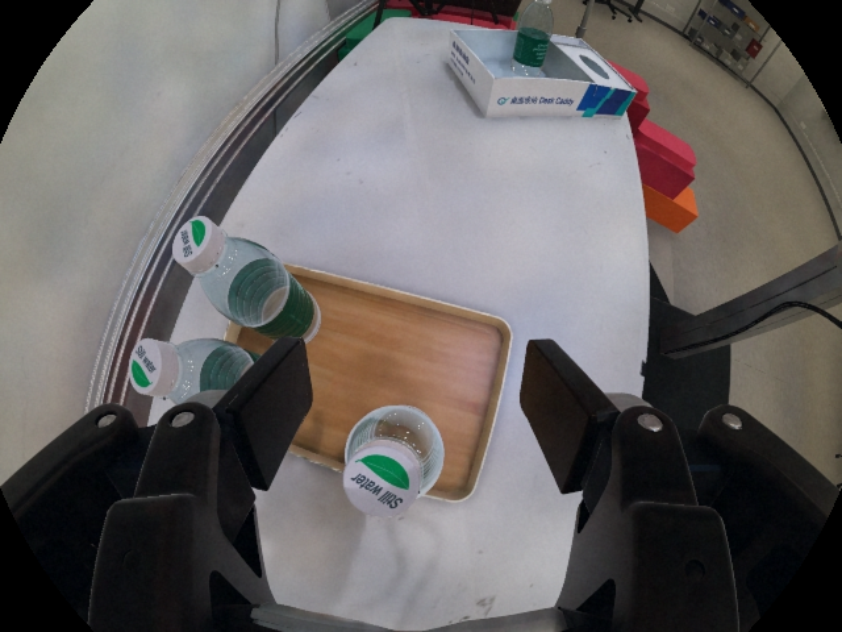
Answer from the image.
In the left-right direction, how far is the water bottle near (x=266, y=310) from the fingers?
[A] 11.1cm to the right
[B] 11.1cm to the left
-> [B] 11.1cm to the left
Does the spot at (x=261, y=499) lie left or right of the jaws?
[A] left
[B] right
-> [A] left
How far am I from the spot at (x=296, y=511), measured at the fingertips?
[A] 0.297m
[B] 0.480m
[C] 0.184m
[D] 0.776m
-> [A] 0.297m
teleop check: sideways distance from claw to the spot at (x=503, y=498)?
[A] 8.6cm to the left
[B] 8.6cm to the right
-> [B] 8.6cm to the right
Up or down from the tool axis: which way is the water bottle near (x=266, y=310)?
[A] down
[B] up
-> [A] down
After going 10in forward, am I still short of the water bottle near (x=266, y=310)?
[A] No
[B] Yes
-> [A] No
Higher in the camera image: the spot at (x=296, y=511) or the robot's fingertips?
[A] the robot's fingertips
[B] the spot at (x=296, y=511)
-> [A] the robot's fingertips
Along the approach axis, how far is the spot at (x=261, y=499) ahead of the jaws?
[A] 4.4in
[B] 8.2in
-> [A] 4.4in
